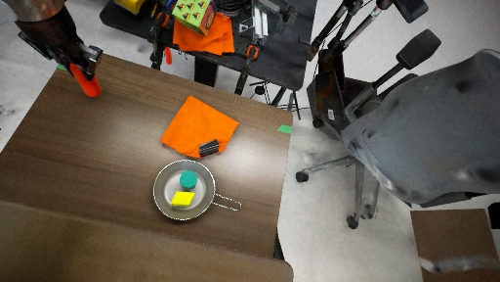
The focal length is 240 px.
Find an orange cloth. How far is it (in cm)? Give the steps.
Pixel: (191, 39)
Edge pixels: (172, 38), (232, 32)
Size in the image = sqrt((232 - 172)**2 + (38 - 32)**2) = 60 px
True size ~ 17.4 cm
Depth = focal length * true size / size in the image = 240 * 17.4 / 60 = 69.6 cm
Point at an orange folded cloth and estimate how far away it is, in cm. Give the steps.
Pixel: (192, 137)
Edge pixels: (174, 118), (225, 147)
Size in the image = sqrt((225 - 174)**2 + (147 - 118)**2) = 59 px
True size ~ 14.9 cm
Depth = focal length * true size / size in the image = 240 * 14.9 / 59 = 60.6 cm
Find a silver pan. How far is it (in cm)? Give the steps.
Pixel: (169, 176)
Edge pixels: (189, 160), (199, 215)
Size in the image = sqrt((199 - 189)**2 + (215 - 160)**2) = 56 px
True size ~ 12.8 cm
Depth = focal length * true size / size in the image = 240 * 12.8 / 56 = 54.9 cm
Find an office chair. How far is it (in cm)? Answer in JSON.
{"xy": [432, 113], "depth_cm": 70.7}
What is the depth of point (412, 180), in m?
0.896
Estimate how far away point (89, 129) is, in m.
0.564
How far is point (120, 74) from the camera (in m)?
0.630
